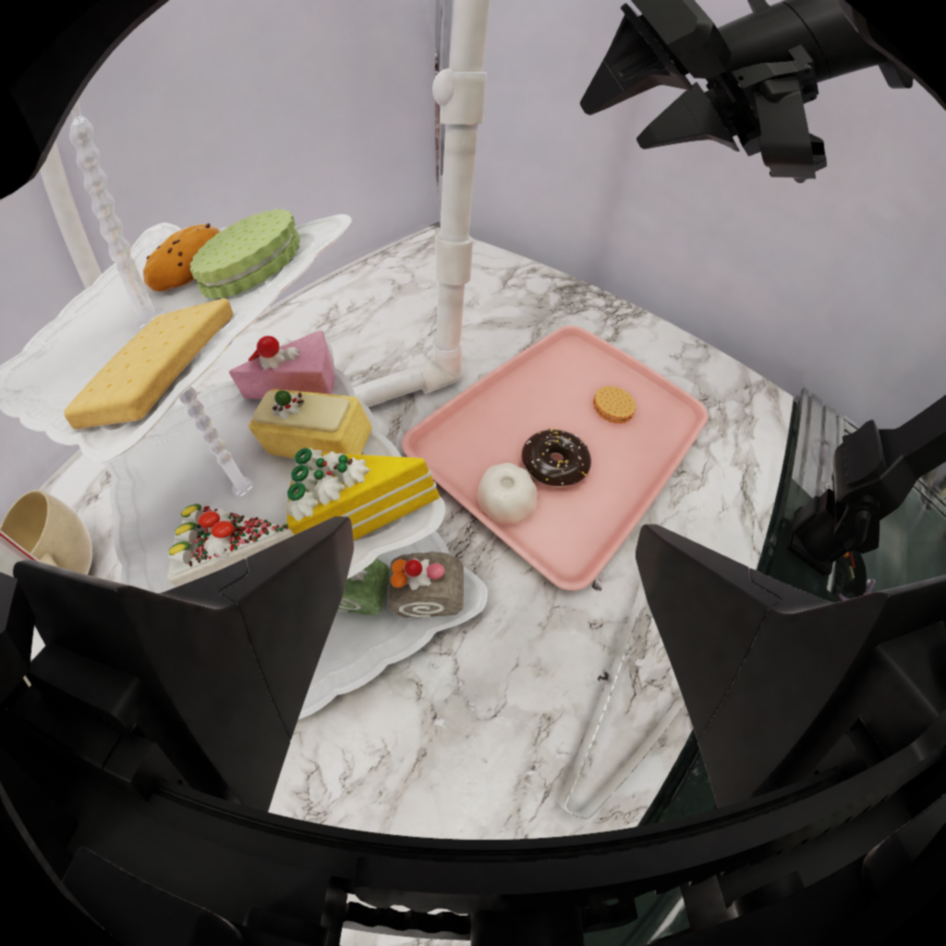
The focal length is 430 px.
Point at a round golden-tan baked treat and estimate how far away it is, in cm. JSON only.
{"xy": [612, 396], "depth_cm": 47.1}
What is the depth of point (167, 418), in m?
0.255
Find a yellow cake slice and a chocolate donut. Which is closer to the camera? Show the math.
Yellow cake slice: pixel (327, 479), depth ≈ 19.2 cm
Chocolate donut: pixel (572, 448), depth ≈ 41.1 cm
Depths: 19.2 < 41.1
Answer: yellow cake slice
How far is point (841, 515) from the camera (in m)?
0.305
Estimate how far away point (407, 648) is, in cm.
29.9
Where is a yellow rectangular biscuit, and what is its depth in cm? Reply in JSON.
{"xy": [147, 354], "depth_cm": 10.0}
